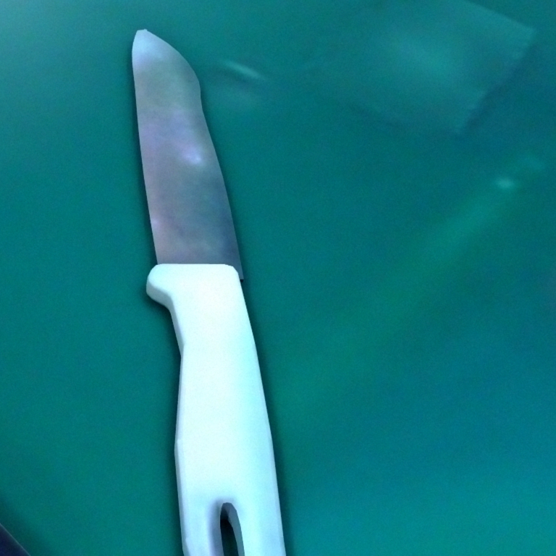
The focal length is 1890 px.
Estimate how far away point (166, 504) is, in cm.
38.1
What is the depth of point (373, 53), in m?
0.494
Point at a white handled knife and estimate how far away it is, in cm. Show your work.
Pixel: (200, 280)
Edges: (154, 301), (241, 288)
Size in pixels = √((241 - 154)² + (301 - 288)²) = 88 px
True size ≈ 2.0 cm
Distance from the camera = focal length × true size / size in pixels = 1890 × 2.0 / 88 = 43.0 cm
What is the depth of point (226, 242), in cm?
43.1
